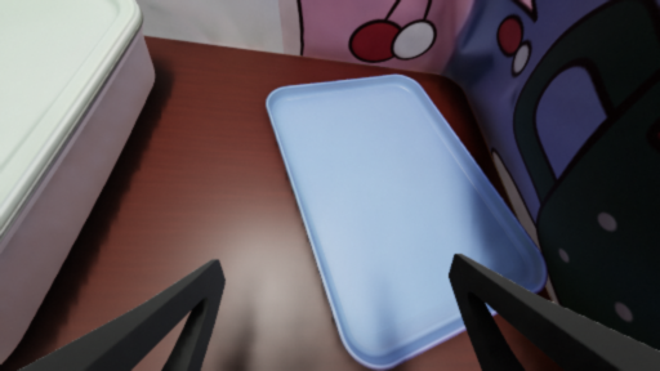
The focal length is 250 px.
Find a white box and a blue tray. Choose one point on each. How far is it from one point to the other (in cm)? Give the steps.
White box: pixel (54, 224), depth ≈ 17.2 cm
Blue tray: pixel (349, 141), depth ≈ 30.0 cm
Offset in the image plane ≈ 23.1 cm
Depth offset = 30.0 - 17.2 = 12.8 cm
Total distance = sqrt(offset in the image plane^2 + depth offset^2) = sqrt(23.1^2 + 12.8^2) = 26.4 cm
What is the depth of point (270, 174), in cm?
26.4
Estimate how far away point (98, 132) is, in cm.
20.1
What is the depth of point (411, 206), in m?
0.269
